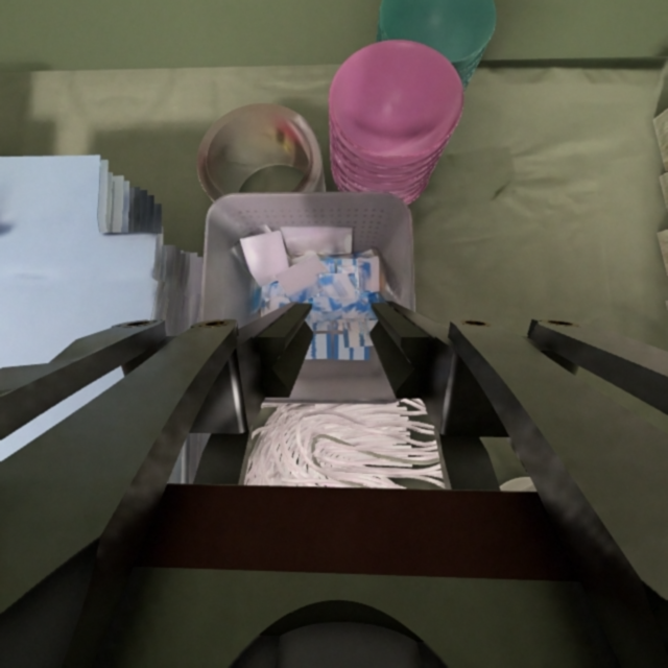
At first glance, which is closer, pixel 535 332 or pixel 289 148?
pixel 535 332

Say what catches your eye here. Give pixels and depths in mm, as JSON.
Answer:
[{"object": "small white card", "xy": [256, 252], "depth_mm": 173}, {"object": "pink bowl", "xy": [384, 88], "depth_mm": 153}]

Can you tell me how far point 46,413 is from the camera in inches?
3.97

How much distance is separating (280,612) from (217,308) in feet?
0.518

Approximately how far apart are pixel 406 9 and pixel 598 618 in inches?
12.35

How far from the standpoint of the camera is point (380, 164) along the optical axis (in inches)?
5.37

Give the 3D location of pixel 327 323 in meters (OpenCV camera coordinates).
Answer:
(-0.006, -0.010, 0.191)

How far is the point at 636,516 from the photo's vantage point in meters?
0.011

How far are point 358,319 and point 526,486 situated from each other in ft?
0.550

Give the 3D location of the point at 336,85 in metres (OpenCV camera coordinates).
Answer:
(0.002, -0.157, 0.136)

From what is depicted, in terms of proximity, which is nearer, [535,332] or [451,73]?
[535,332]

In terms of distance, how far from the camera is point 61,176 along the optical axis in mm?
123

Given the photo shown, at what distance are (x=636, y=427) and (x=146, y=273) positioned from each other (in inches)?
6.23

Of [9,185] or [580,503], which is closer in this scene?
[580,503]

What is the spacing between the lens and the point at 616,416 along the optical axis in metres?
0.018

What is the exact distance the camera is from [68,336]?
0.348 ft

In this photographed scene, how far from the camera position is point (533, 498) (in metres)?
0.016

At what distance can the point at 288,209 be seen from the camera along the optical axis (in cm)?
15.1
